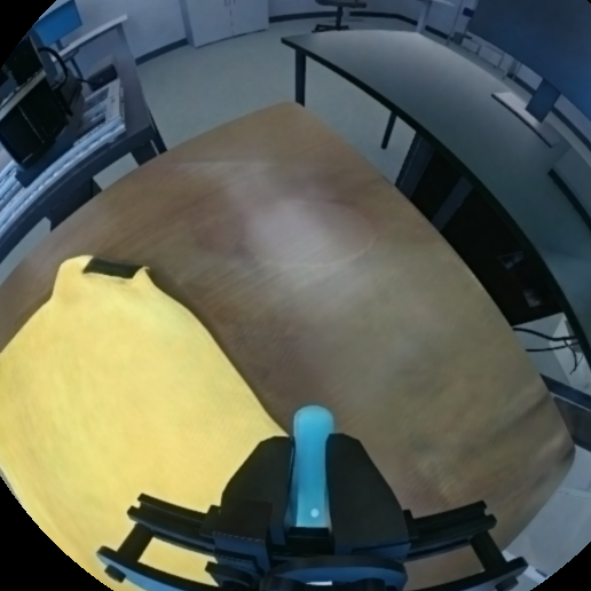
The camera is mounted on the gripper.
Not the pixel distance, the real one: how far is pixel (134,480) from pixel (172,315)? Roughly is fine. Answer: about 0.11 m
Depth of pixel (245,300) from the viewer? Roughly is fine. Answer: about 0.15 m
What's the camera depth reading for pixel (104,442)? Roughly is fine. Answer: about 0.12 m
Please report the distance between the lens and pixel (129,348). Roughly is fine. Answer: about 0.14 m
